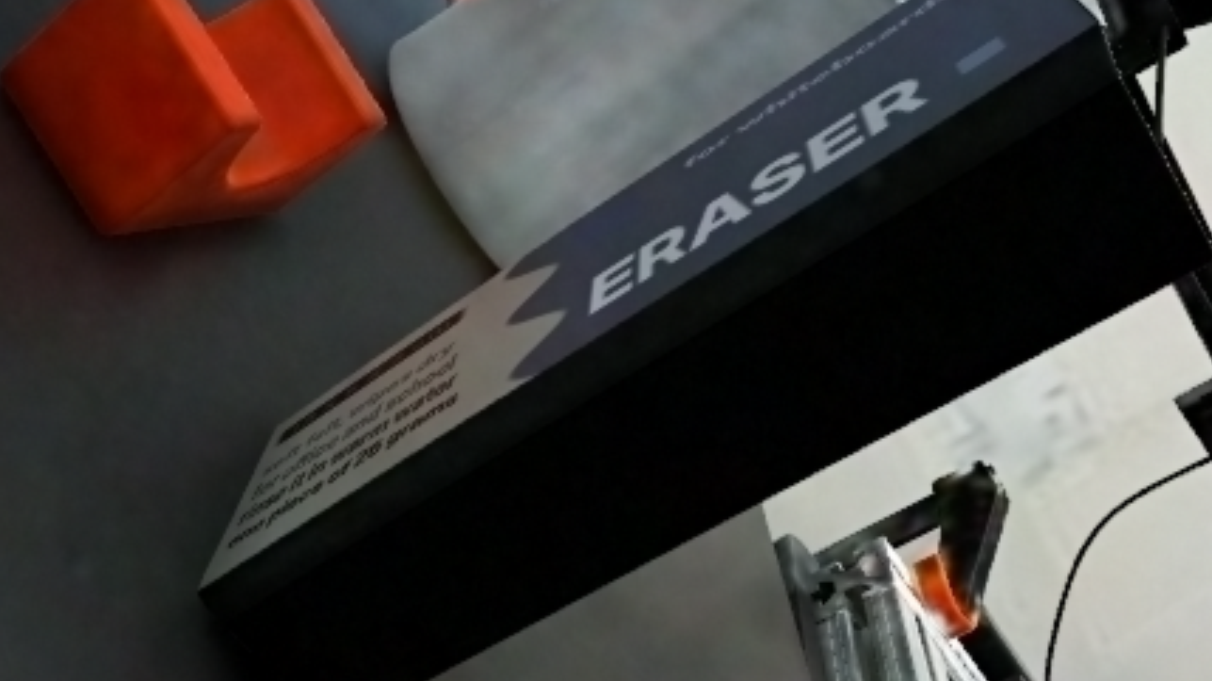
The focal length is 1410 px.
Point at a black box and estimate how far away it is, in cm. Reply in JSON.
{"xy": [798, 346], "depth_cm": 16.0}
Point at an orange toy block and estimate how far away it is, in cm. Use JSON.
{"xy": [173, 139], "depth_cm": 20.9}
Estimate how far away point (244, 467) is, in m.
0.219
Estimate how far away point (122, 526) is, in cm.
18.8
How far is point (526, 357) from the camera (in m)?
0.175
